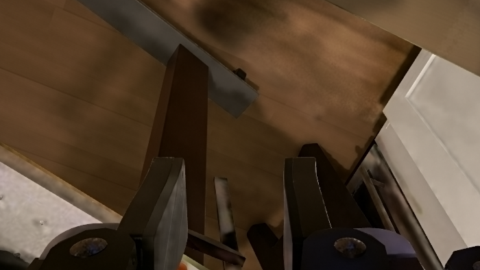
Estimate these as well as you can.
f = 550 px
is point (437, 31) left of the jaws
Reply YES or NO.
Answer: NO
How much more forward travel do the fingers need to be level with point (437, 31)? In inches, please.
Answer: 9.6in or so.
